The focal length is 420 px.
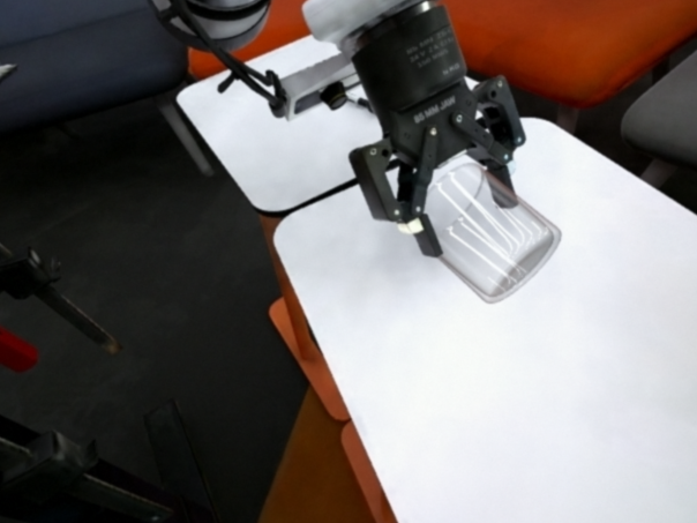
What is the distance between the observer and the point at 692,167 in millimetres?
791

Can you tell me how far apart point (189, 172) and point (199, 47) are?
1428 millimetres

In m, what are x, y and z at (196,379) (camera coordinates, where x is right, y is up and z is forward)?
(-0.388, -0.301, 1.063)

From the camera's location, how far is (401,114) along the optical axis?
0.308m

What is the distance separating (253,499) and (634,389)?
80.1cm

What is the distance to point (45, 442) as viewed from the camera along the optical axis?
0.255m

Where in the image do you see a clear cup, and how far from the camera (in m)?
(514, 247), 0.296 m

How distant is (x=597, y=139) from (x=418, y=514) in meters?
1.542

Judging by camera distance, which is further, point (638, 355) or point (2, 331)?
point (2, 331)

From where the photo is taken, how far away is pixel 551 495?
0.261 metres

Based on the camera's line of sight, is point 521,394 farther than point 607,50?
No

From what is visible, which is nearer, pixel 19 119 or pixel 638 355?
pixel 638 355

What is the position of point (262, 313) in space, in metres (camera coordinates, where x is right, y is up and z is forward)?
(-0.241, -0.146, 1.169)

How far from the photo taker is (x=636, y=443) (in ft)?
0.895

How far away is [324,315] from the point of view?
1.222ft

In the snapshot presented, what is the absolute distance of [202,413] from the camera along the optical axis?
3.280 ft

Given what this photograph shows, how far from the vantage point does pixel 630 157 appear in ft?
4.475

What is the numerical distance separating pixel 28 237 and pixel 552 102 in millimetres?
2044
